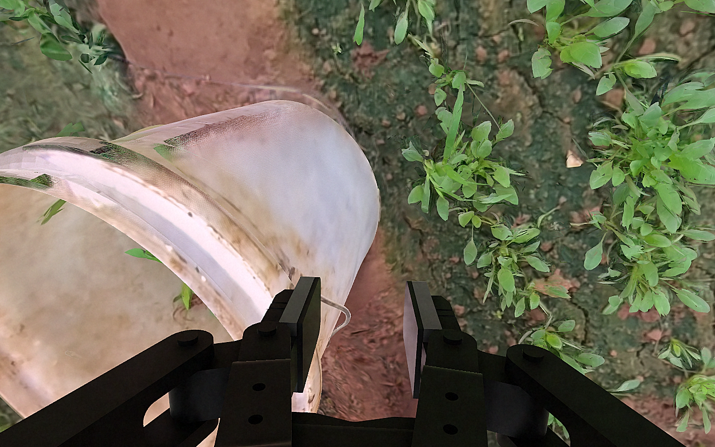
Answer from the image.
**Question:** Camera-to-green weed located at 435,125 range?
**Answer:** It's 50.4 cm away.

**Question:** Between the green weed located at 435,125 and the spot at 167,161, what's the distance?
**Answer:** Best guess: 32.2 cm.

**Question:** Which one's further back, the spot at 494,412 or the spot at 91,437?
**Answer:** The spot at 494,412 is deeper.

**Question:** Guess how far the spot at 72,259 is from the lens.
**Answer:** Around 39.0 cm.

